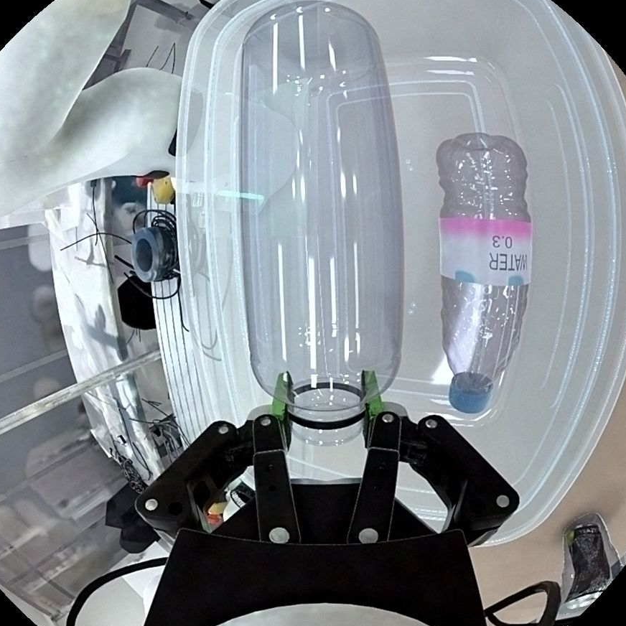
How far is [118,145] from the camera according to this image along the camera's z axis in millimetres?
156

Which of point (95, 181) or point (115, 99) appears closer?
point (115, 99)

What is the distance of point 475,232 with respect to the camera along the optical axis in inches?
4.54

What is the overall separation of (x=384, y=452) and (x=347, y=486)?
0.060 ft

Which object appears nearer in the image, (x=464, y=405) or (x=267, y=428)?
(x=267, y=428)

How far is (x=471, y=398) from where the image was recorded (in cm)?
15.1

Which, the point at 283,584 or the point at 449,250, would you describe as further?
the point at 449,250

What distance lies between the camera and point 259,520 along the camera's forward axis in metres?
0.068

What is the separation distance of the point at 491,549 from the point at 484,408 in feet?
0.983

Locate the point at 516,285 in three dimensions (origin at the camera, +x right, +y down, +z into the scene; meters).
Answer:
(0.103, -0.014, 0.115)

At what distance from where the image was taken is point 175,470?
8.7cm

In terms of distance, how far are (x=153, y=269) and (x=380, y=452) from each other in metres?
0.540

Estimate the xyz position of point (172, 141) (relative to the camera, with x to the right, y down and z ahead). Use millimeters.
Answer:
(-119, -148, 187)

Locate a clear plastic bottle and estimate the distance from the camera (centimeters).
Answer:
[327, 92], 7.8 centimeters

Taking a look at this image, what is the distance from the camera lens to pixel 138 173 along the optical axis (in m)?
0.206

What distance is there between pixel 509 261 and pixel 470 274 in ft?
0.071

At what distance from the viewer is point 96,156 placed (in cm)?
15.4

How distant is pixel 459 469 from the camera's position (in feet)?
0.271
